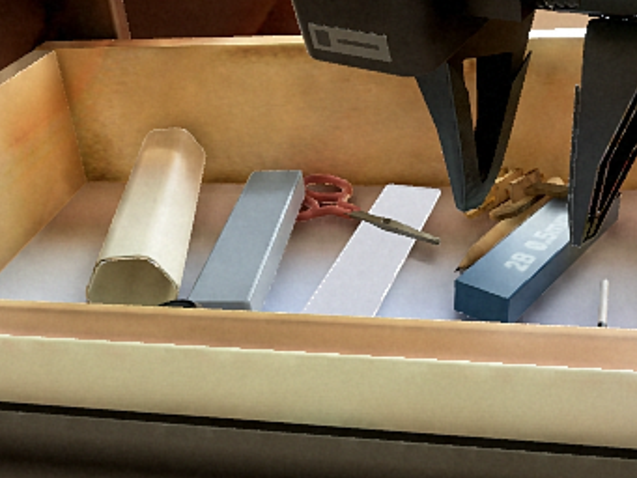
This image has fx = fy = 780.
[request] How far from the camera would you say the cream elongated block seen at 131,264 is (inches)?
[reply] 13.3 inches
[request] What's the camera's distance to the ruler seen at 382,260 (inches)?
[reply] 13.0 inches
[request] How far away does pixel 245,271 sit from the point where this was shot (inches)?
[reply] 12.0 inches
